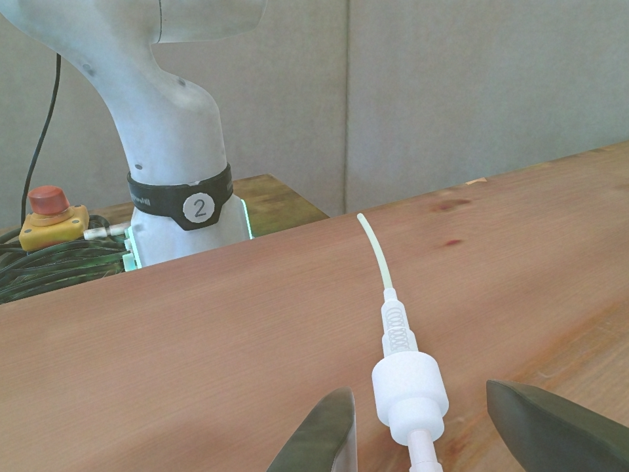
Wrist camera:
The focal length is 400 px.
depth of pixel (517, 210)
about 337 mm
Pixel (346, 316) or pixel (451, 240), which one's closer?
pixel (346, 316)
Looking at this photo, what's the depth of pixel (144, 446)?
about 160 mm
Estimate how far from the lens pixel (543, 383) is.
about 174 mm
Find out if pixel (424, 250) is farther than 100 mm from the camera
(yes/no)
yes
